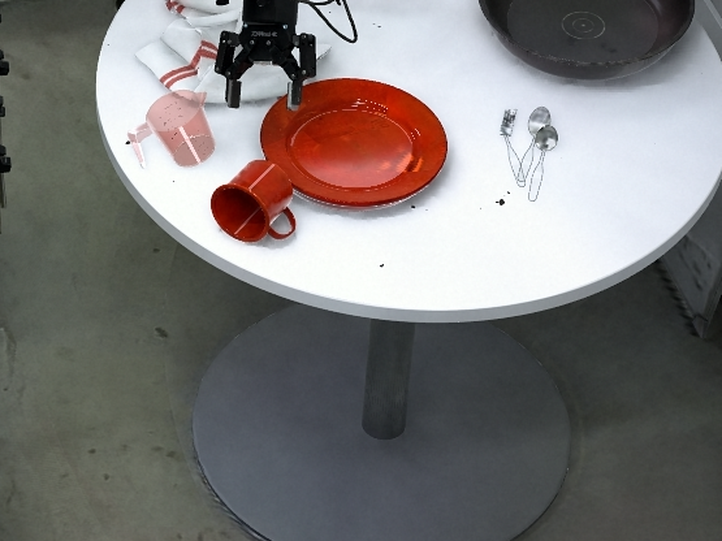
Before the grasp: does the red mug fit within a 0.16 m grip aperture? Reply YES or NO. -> YES
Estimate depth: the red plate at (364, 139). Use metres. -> 4.56 m
